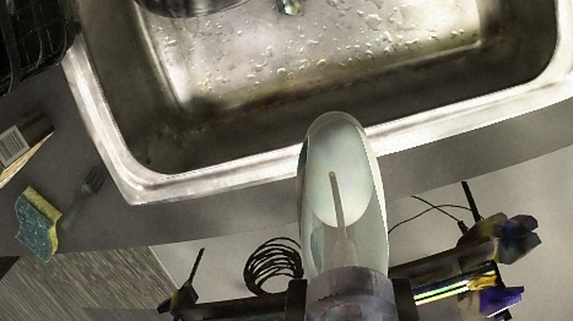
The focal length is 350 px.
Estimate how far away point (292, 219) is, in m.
0.367
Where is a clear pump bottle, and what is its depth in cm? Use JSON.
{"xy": [344, 222], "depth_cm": 11.6}
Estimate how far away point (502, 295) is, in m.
0.407
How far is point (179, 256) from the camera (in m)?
1.507
